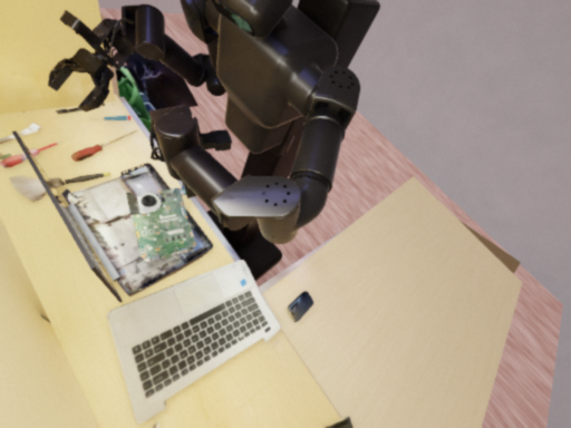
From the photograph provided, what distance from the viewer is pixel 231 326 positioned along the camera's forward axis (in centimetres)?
67.9

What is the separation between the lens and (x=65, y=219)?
0.47 m

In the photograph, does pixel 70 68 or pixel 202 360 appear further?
pixel 70 68

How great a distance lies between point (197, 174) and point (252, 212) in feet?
0.51

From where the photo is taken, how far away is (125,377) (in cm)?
55.2

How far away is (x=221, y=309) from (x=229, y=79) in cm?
61.1

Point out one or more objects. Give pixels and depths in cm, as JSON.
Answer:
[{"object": "green motherboard", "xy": [165, 224], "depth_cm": 72.4}, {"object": "small dark slab", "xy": [307, 303], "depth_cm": 78.3}, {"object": "silver keyboard top case", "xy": [211, 305], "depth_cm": 69.0}, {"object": "light wood furniture", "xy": [267, 284], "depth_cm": 79.0}]

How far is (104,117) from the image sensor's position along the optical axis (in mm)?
907

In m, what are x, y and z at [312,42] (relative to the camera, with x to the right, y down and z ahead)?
(0.063, -0.392, 0.603)

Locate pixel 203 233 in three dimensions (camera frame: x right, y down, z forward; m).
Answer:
(-0.247, 0.059, 0.793)

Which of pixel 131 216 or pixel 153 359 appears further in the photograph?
pixel 131 216

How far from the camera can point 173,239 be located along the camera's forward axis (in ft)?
2.33

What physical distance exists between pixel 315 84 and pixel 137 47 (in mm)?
549

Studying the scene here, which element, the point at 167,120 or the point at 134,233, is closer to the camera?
the point at 167,120

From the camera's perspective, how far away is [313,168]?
0.47 meters

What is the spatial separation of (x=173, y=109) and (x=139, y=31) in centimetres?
41.0

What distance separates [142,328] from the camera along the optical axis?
0.61 metres

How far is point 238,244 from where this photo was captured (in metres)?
1.60
